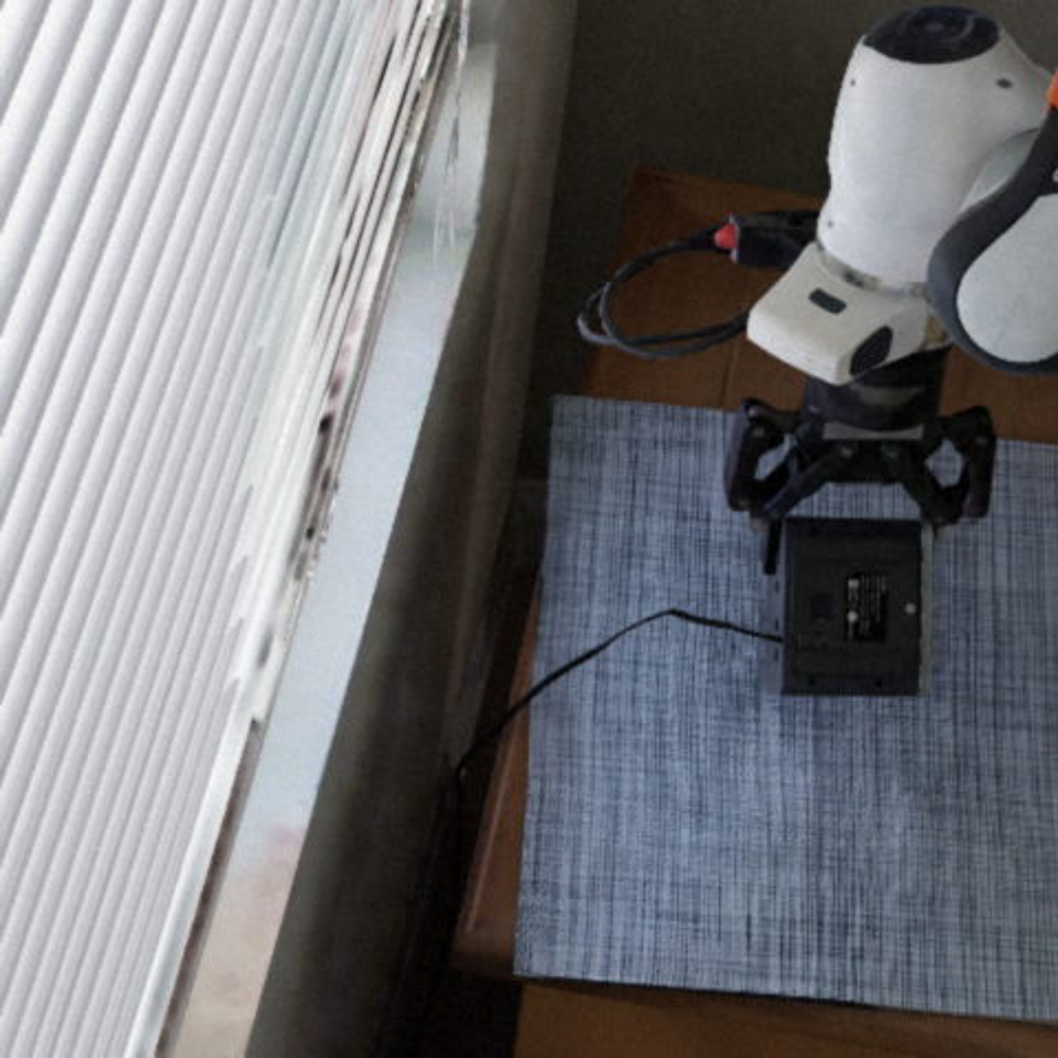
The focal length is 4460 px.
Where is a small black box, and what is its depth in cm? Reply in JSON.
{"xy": [858, 624], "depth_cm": 245.0}
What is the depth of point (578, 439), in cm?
265.7
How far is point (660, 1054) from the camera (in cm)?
249.5
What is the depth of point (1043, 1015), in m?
2.40
